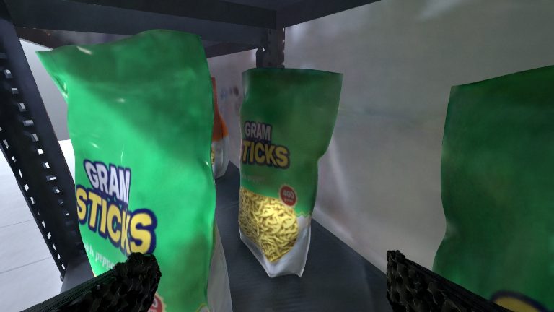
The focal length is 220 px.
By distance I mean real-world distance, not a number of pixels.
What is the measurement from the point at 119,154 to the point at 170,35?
0.087m

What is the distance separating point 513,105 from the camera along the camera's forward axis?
10.0 cm

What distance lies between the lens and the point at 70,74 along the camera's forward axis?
0.147 m

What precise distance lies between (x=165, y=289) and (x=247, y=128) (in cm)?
19.2

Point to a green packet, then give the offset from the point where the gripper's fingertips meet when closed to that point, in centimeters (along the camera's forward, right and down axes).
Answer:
(291,151), offset (15.0, 1.9, -5.0)

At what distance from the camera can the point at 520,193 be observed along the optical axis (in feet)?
0.297

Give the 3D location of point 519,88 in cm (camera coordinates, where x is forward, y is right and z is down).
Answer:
(9.9, 11.2, -3.1)

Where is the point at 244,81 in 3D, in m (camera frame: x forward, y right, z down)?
(0.322, -0.048, -0.112)

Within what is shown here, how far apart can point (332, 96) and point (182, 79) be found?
0.137m

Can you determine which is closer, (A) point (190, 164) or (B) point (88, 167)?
(A) point (190, 164)

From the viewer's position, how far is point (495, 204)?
9.9 cm

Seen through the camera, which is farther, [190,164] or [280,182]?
[280,182]

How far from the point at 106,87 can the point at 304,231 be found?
0.788 ft

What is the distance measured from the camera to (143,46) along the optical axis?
0.105m

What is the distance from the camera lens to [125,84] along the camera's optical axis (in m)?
0.122

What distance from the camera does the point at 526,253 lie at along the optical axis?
91 mm

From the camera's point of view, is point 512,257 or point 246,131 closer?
point 512,257

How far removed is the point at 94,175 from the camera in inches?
6.46
